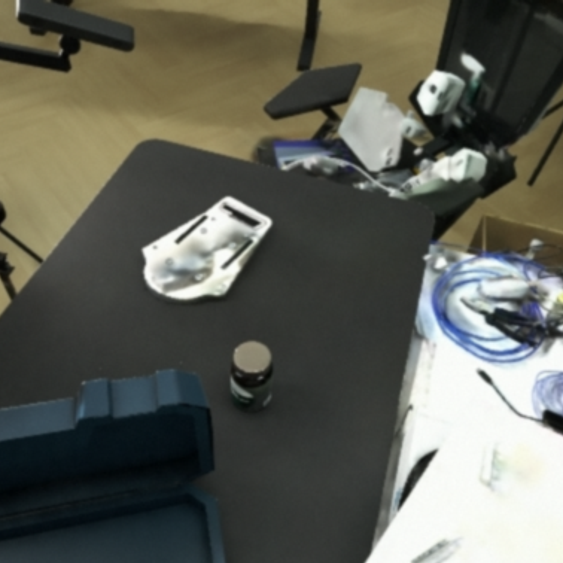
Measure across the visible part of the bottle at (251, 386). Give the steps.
Real size: about 6.0 cm
Endpoints: (230, 386), (271, 386)
Size in the image = 271 - 230 = 41 px
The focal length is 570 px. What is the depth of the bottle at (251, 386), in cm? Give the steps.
Depth = focal length * real size / size in the image = 570 * 6.0 / 41 = 83.4 cm
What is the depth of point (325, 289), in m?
1.08
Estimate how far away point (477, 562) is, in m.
0.63
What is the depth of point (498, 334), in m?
1.08
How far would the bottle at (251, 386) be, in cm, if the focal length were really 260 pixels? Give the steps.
Depth = focal length * real size / size in the image = 260 * 6.0 / 41 = 38.0 cm
